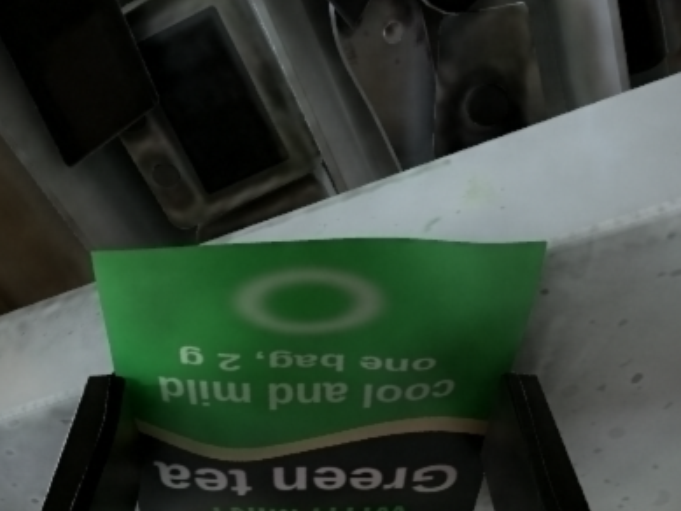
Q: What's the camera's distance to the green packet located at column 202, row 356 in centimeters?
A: Around 10.6 centimetres
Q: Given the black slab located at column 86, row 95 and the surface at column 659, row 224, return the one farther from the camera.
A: The black slab located at column 86, row 95
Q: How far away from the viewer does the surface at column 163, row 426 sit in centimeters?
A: Around 11.6 centimetres
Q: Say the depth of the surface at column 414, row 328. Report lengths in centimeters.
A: Around 10.5 centimetres
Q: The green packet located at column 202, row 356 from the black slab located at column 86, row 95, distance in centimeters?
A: Around 14.6 centimetres
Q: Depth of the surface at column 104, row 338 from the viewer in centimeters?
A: Around 13.7 centimetres
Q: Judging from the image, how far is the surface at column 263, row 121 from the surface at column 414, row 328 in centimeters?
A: Around 15.5 centimetres
